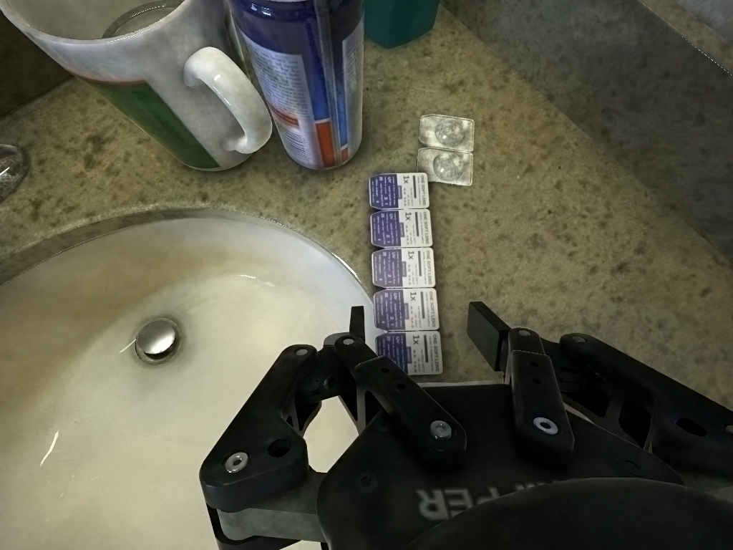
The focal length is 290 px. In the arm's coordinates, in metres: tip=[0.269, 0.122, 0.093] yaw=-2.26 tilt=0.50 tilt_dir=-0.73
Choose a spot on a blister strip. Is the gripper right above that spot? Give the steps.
Blister strip: at (401, 223)
Where the gripper would land: (406, 318)
Offset right in the image ≈ 0.000 m
Offset up in the image ≈ 0.069 m
Image right, in the arm's axes = (cos(yaw), sin(yaw)) = (cos(-2.26), sin(-2.26)) = (-0.636, -0.772)
Image up, in the arm's axes = (-sin(yaw), cos(yaw)) = (0.772, -0.636)
Move = offset right × image right + offset up × image up = 0.000 × (-0.636, -0.772) + 0.069 × (0.772, -0.636) = (0.053, -0.044) m
New position = tip + move = (0.269, 0.122) + (0.053, -0.044) = (0.322, 0.078) m
Length of the move = √(0.053² + (-0.044)²) = 0.069 m
Lined up (within 0.02 m)? 0.069 ≥ 0.02, so no
